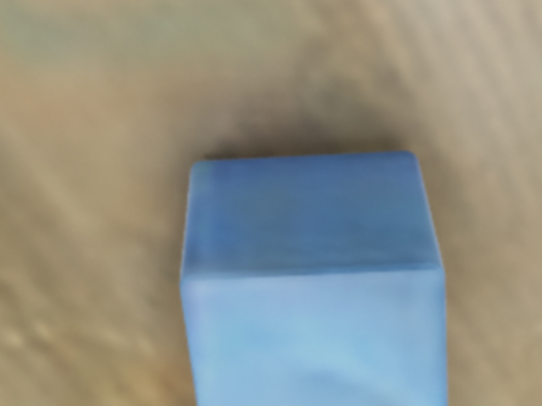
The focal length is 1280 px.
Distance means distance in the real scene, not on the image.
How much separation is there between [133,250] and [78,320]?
0.01 m

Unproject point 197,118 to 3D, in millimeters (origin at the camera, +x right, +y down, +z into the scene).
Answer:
(-9, -11, 161)

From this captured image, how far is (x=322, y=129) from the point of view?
6.38 inches

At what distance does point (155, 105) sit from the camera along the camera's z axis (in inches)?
6.30

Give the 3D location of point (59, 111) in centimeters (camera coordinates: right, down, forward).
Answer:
(-2.7, -1.2, 16.0)

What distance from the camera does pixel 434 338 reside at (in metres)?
0.14

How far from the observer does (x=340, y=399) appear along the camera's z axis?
5.74 inches

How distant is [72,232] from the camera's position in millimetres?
169

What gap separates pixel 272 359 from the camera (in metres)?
0.14

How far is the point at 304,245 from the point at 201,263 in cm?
1.2

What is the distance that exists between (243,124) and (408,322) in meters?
0.04

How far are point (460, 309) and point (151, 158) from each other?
4.7 cm

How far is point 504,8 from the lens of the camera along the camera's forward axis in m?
0.15

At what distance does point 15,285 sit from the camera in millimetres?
173

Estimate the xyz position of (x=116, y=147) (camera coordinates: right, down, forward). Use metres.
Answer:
(-0.020, -0.007, 0.163)

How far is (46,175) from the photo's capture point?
16.5 cm
